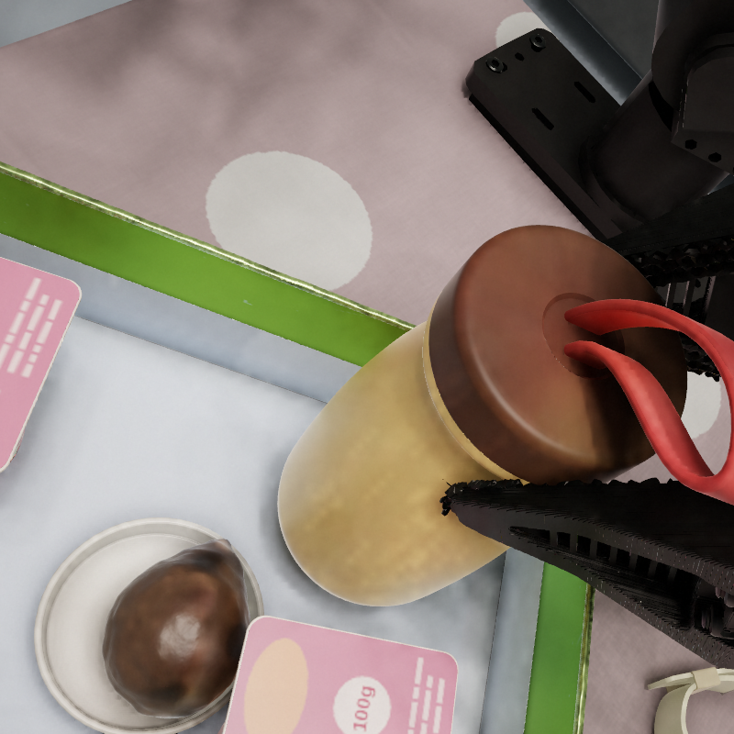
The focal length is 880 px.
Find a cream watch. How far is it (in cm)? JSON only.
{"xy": [667, 721], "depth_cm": 34.4}
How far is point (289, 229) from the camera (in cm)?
37.9
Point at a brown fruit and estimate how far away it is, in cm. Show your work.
Pixel: (182, 624)
Edge pixels: (148, 567), (212, 701)
Size in pixels = √((212 − 148)² + (701 − 567)²) = 148 px
True size ≈ 4.3 cm
Distance from the camera = focal length × true size ÷ size in pixels = 880 × 4.3 ÷ 148 = 25.6 cm
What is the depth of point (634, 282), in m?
0.22
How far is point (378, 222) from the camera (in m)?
0.40
